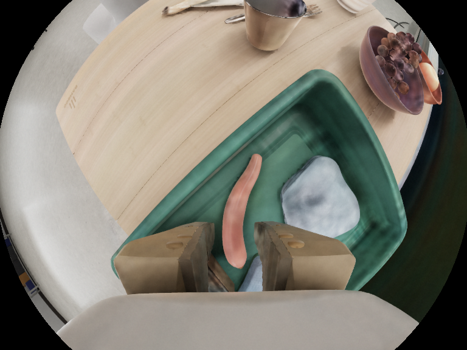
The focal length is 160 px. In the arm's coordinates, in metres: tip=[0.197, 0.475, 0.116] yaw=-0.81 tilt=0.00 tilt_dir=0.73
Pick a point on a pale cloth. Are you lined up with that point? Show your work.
Pale cloth: pixel (306, 195)
Spot straight below the gripper: (233, 213)
Offset right in the picture: about 0.092 m
Offset up in the picture: about 0.014 m
Picture right, in the arm's axes = (cos(yaw), sin(yaw)) = (cos(-0.81), sin(-0.81)) = (0.689, -0.724)
Picture up, in the arm's axes = (-sin(yaw), cos(yaw)) = (0.724, 0.689)
Move = offset right * picture right + offset up * picture up = 0.092 * (0.689, -0.724) + 0.014 * (0.724, 0.689) = (0.074, -0.057) m
Goal = tip + move = (0.197, 0.475) + (0.074, -0.057) = (0.271, 0.418) m
Distance to move = sqrt(0.074^2 + (-0.057)^2) = 0.093 m
Lined up (within 0.02 m)? 0.093 >= 0.02, so no
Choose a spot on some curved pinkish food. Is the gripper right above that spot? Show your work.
Curved pinkish food: pixel (231, 240)
Spot straight below the gripper: (233, 213)
Offset right in the picture: about -0.003 m
Offset up in the picture: about -0.033 m
Picture right, in the arm's axes = (cos(yaw), sin(yaw)) = (cos(-0.81), sin(-0.81)) = (0.689, -0.724)
Picture up, in the arm's axes = (-sin(yaw), cos(yaw)) = (0.724, 0.689)
Move = offset right * picture right + offset up * picture up = -0.003 * (0.689, -0.724) + (-0.033) * (0.724, 0.689) = (-0.026, -0.021) m
Goal = tip + move = (0.197, 0.475) + (-0.026, -0.021) = (0.171, 0.454) m
Distance to move = sqrt((-0.026)^2 + (-0.021)^2) = 0.033 m
Lined up (within 0.02 m)? 0.033 >= 0.02, so no
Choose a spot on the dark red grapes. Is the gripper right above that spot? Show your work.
Dark red grapes: pixel (394, 83)
Spot straight below the gripper: (233, 213)
Offset right in the picture: about 0.257 m
Offset up in the picture: about 0.190 m
Picture right, in the arm's axes = (cos(yaw), sin(yaw)) = (cos(-0.81), sin(-0.81)) = (0.689, -0.724)
Picture up, in the arm's axes = (-sin(yaw), cos(yaw)) = (0.724, 0.689)
Move = offset right * picture right + offset up * picture up = 0.257 * (0.689, -0.724) + 0.190 * (0.724, 0.689) = (0.315, -0.055) m
Goal = tip + move = (0.197, 0.475) + (0.315, -0.055) = (0.512, 0.420) m
Distance to move = sqrt(0.315^2 + (-0.055)^2) = 0.320 m
Lined up (within 0.02 m)? 0.320 >= 0.02, so no
